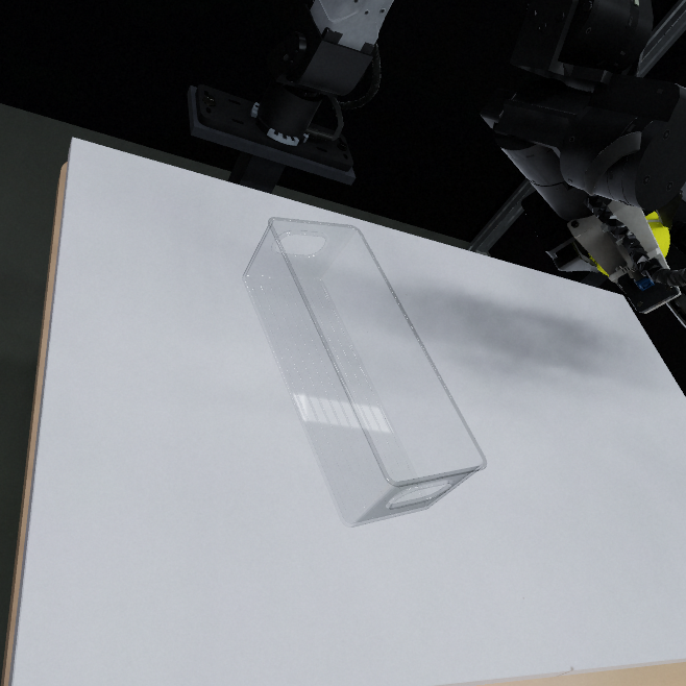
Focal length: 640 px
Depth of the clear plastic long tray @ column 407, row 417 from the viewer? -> 55.6 centimeters
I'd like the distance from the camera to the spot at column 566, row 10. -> 40.9 centimeters
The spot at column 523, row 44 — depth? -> 43.5 centimeters
